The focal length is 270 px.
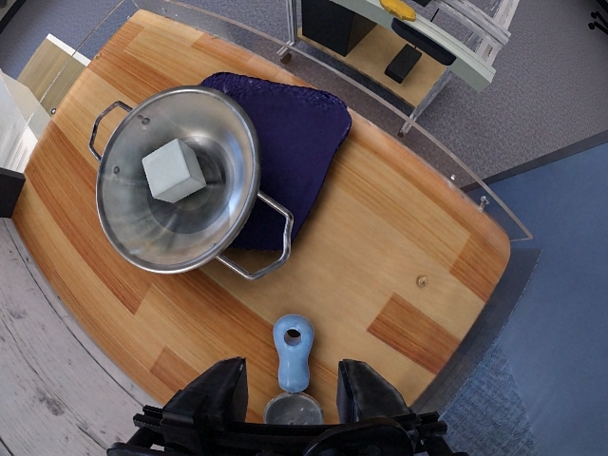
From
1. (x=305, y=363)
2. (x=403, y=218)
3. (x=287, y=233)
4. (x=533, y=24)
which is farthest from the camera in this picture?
(x=533, y=24)

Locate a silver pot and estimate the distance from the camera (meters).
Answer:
[187,221], 0.149 meters

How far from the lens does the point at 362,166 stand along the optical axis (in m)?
0.163

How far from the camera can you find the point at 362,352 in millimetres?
157

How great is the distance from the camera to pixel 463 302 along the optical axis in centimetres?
15.7

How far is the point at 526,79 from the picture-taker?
2.585ft

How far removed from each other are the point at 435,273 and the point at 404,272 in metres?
0.022

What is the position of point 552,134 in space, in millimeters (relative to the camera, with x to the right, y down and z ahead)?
(1045, -394, 773)

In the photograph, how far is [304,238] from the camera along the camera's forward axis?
0.161 metres

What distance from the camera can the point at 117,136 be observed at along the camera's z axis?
12.4 centimetres

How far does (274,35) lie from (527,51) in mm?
1173

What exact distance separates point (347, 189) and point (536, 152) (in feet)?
3.598

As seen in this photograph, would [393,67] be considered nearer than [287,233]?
No

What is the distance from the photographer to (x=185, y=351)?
0.517 feet

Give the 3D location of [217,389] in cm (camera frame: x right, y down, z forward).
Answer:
(-2.9, 5.4, 7.7)

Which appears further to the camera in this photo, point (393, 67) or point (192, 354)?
point (393, 67)

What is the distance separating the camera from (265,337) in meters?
0.158

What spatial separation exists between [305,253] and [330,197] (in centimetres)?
3.6
